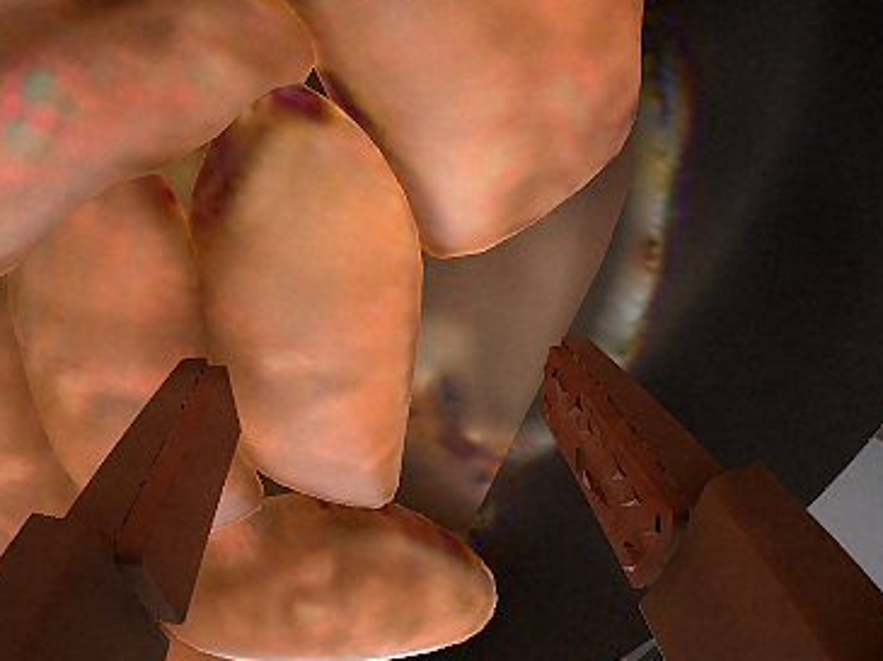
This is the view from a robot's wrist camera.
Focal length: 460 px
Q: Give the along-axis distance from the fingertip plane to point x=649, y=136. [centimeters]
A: 1.0 cm
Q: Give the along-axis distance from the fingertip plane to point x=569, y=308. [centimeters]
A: 1.8 cm
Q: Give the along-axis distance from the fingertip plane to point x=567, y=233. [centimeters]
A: 1.6 cm
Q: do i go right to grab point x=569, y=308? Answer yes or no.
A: yes
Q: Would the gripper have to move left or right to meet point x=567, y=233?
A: right
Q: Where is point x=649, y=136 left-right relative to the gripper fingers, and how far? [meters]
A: 0.043 m right
